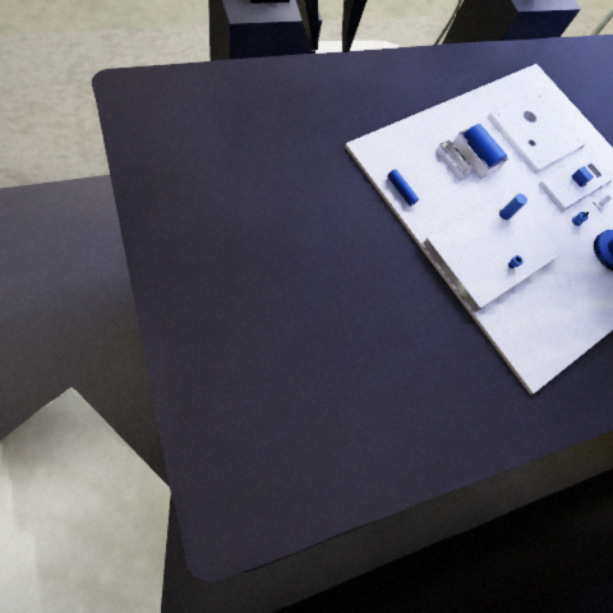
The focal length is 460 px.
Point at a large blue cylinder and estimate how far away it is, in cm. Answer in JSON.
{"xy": [483, 147], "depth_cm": 61.0}
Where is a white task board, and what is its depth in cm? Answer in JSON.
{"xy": [469, 196], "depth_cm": 61.2}
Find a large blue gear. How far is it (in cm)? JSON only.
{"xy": [604, 245], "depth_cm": 61.4}
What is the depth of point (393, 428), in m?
0.485
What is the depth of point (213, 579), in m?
0.405
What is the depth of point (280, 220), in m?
0.549
